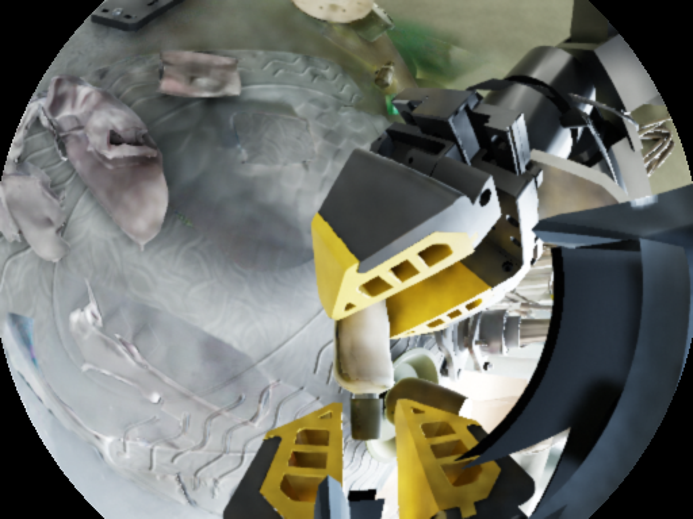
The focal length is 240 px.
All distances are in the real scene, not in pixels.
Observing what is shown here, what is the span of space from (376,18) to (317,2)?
107 mm

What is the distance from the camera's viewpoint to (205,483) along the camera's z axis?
0.339ft

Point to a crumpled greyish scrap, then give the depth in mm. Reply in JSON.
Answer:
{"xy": [140, 211], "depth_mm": 105}

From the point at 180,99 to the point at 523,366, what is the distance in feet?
2.285

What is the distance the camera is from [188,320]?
128 mm

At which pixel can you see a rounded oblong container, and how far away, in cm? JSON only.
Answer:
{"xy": [370, 346], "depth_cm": 9.5}

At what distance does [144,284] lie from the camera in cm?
11.2

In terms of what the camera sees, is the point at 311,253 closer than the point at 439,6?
Yes

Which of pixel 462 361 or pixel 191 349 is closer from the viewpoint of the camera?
pixel 191 349

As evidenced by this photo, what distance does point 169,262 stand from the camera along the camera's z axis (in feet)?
0.408

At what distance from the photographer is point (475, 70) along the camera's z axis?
322 mm

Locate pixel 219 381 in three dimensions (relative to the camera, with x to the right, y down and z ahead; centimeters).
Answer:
(-8.4, 8.2, 13.4)

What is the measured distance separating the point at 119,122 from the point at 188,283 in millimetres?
109

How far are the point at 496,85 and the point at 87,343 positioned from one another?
0.263 meters

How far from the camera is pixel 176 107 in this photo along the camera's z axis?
0.127 m

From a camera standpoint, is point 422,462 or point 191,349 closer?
point 422,462

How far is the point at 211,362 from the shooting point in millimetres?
133

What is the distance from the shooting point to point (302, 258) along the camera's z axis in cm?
19.0

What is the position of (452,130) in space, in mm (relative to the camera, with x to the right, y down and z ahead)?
(35, -42, 67)
